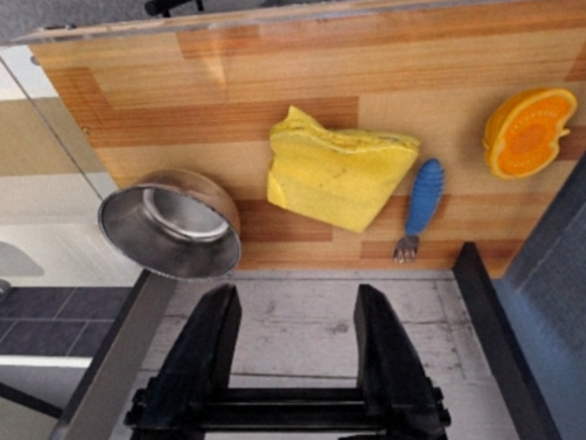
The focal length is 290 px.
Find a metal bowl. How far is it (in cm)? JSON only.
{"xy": [157, 235], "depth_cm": 30.2}
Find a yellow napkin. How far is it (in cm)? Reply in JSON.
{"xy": [309, 157], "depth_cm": 22.3}
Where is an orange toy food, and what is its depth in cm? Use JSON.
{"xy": [533, 119], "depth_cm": 17.8}
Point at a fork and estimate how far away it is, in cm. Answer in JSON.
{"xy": [433, 174], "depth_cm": 23.1}
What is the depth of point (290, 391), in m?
0.10
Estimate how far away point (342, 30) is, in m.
0.18
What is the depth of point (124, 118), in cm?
22.6
